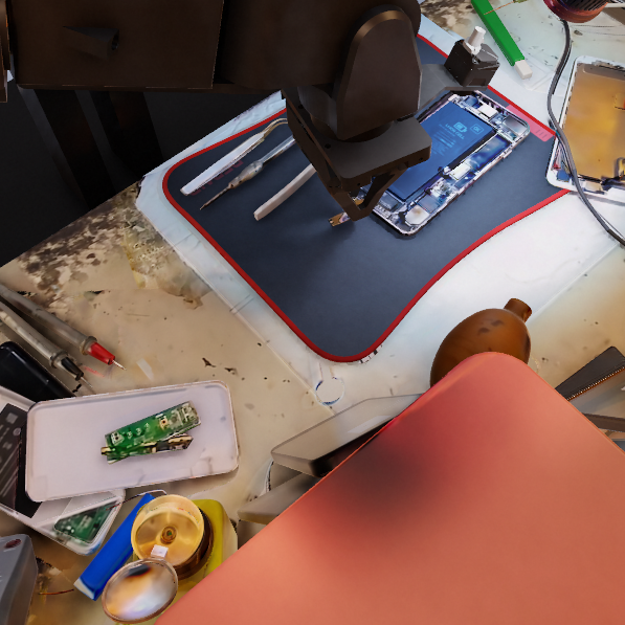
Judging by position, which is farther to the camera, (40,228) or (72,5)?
(40,228)

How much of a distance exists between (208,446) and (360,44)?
0.275 metres

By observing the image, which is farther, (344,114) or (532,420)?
(344,114)

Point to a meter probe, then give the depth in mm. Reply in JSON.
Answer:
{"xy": [2, 312], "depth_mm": 579}

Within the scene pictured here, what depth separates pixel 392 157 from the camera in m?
0.493

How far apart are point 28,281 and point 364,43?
332 mm

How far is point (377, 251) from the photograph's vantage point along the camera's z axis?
1.977 feet

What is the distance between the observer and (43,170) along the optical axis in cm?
127.1

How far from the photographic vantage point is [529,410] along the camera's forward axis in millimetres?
311

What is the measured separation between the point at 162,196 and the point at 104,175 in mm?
599

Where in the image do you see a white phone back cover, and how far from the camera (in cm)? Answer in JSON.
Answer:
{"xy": [68, 424], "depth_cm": 52.5}

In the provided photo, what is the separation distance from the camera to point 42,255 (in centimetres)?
61.7

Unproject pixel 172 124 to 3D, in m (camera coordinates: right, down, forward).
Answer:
(-0.236, -0.316, 1.310)

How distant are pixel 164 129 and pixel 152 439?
0.886m

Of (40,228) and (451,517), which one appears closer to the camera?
(451,517)

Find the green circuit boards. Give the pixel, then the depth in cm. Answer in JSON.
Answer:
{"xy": [142, 431], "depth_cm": 52.4}

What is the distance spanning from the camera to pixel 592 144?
2.108 feet

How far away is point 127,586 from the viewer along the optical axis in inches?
15.25

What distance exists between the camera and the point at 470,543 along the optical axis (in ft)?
0.941

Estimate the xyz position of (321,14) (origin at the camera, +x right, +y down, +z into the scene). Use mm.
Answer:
(5, -155, 405)
